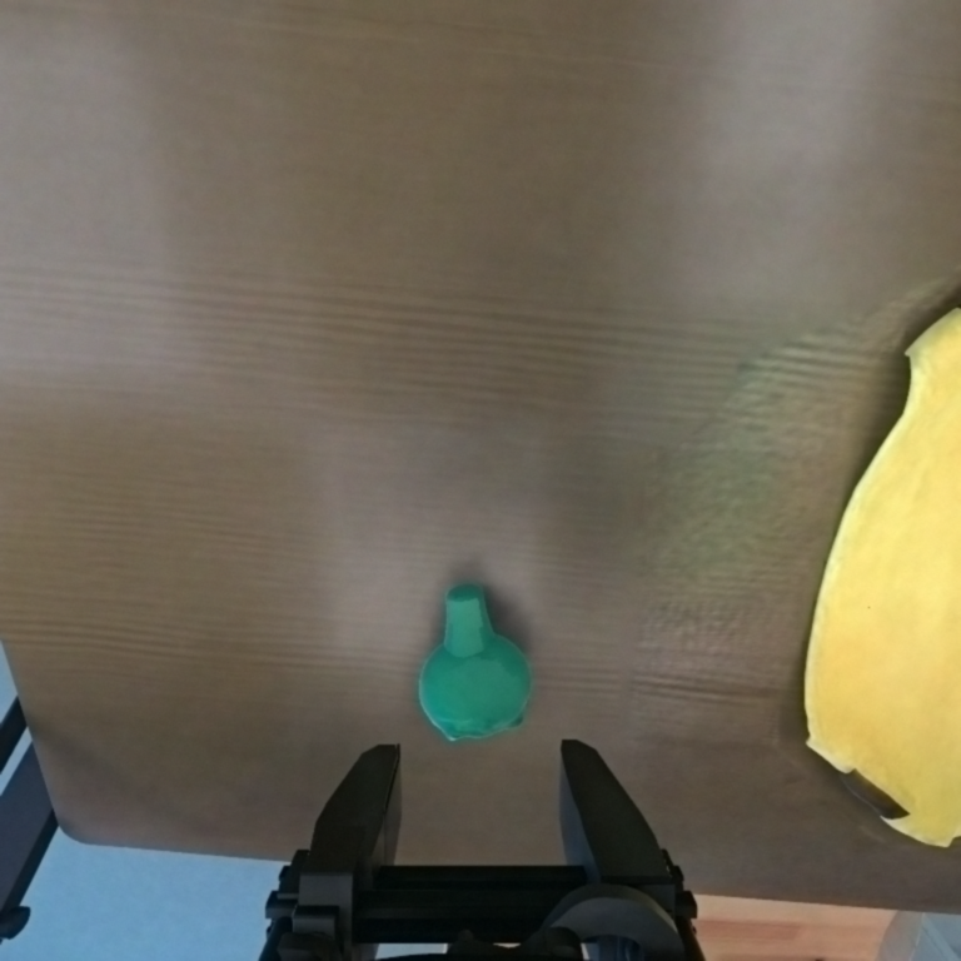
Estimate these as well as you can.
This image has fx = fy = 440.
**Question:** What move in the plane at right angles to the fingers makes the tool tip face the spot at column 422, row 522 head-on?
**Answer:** 0.9 inches left; 3.1 inches up.

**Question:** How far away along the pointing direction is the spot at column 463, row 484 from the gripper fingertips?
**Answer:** 1.2 inches.

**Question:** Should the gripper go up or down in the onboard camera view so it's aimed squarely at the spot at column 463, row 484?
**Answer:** Up.

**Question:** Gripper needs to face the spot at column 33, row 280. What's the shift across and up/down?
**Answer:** 6.0 inches left; 6.5 inches up.

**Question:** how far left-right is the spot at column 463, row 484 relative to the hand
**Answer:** 0.3 inches left.

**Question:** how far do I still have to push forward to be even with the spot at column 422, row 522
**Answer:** 1.3 inches.

